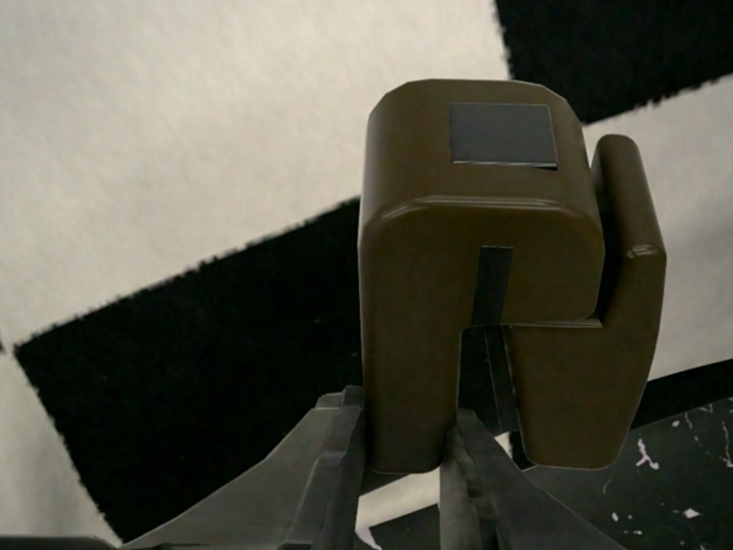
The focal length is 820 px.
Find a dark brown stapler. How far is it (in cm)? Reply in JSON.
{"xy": [450, 165], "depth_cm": 9.7}
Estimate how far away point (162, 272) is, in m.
0.209
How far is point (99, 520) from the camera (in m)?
0.258
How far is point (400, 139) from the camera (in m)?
0.101
